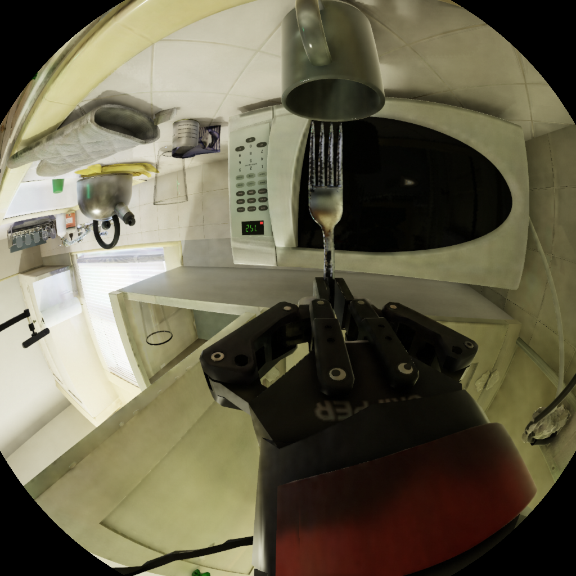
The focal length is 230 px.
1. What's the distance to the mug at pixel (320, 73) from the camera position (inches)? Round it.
4 inches.
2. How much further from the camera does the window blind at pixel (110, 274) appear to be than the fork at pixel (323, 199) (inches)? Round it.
30 inches.
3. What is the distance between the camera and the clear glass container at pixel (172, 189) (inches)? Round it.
17 inches.
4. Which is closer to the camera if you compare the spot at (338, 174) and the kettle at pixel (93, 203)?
The spot at (338, 174).
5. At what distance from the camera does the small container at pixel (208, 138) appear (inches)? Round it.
14 inches.
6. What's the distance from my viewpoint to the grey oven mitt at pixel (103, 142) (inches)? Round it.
8 inches.
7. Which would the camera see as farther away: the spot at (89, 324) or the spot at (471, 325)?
The spot at (89, 324).
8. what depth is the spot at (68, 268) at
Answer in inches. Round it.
40 inches.
